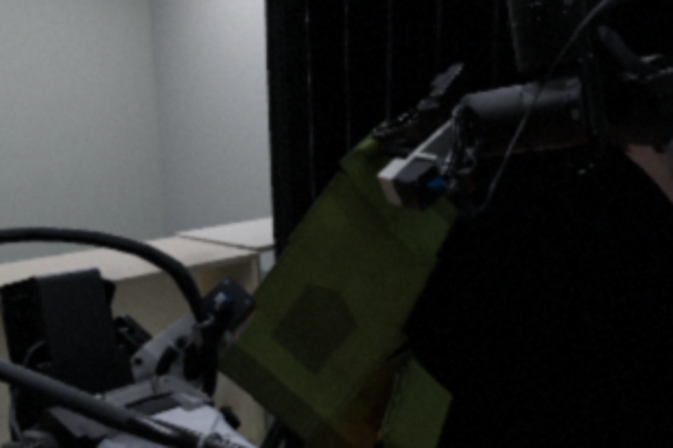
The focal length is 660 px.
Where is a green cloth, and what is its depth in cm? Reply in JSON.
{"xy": [344, 383], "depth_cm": 70.3}
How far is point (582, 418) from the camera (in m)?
1.861
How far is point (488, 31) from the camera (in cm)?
201.0
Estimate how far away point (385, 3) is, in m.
2.166
